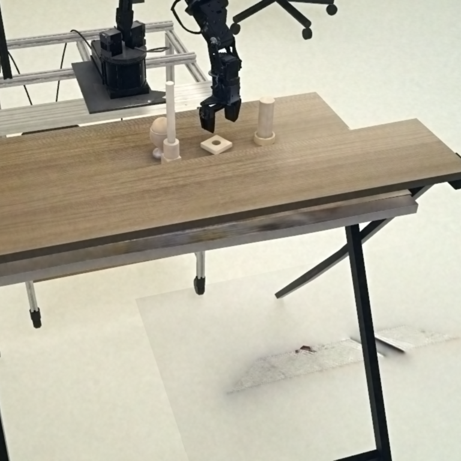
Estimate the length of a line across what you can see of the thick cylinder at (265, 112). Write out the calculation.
True size ≈ 8.2 cm
Endpoints: (264, 138), (267, 96)
Size in the image = √((267 − 264)² + (138 − 96)²) = 42 px
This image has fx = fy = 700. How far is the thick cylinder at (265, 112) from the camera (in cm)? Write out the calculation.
Depth = focal length × true size ÷ size in the image = 700 × 8.2 ÷ 42 = 136.7 cm
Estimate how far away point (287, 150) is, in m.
1.11
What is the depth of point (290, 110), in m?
1.49
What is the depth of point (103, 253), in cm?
111.4
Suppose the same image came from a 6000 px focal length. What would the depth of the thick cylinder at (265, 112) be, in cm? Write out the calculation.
Depth = focal length × true size ÷ size in the image = 6000 × 8.2 ÷ 42 = 1171.4 cm
